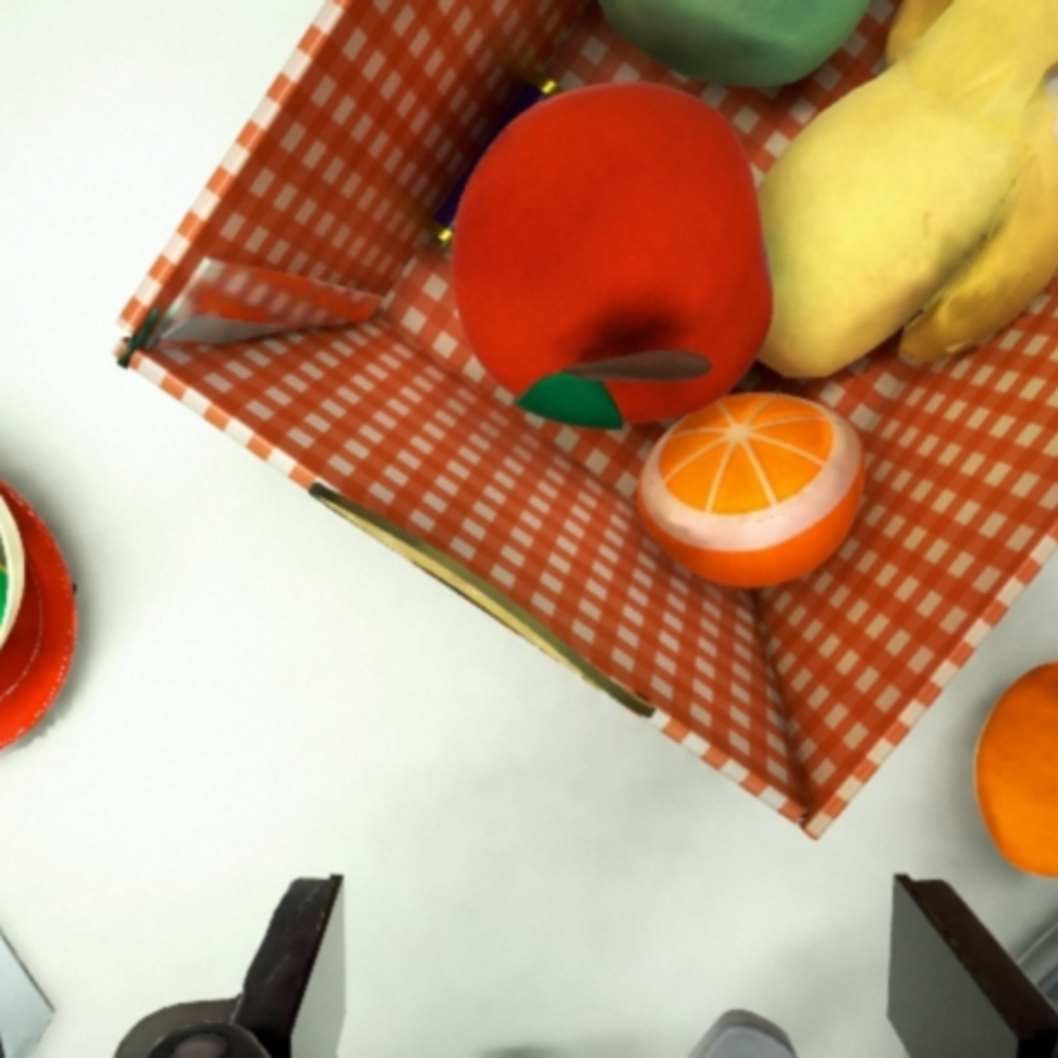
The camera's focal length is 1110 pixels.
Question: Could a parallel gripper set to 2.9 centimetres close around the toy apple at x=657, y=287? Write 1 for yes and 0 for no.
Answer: 0

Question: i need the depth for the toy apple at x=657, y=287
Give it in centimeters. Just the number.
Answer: 23.2

